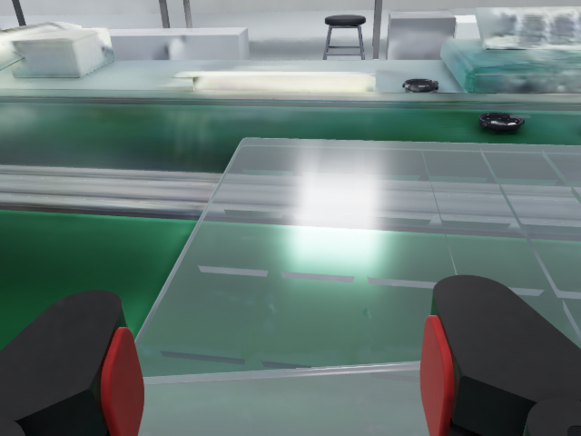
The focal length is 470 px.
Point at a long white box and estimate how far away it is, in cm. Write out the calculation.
Pixel: (349, 84)
Opposite edges: (192, 81), (375, 81)
Apparent size = 375 − 192 = 183 px
Physical size ≈ 26.0 cm
Depth = focal length × physical size / apparent size = 470 × 26.0 / 183 = 66.8 cm
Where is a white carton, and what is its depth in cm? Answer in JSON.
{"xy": [60, 46], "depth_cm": 76.9}
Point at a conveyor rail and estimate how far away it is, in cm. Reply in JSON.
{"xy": [9, 184], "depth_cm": 42.8}
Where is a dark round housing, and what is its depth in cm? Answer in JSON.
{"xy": [486, 120], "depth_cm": 53.7}
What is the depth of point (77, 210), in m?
0.384
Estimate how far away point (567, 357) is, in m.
0.120
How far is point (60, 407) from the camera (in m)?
0.116
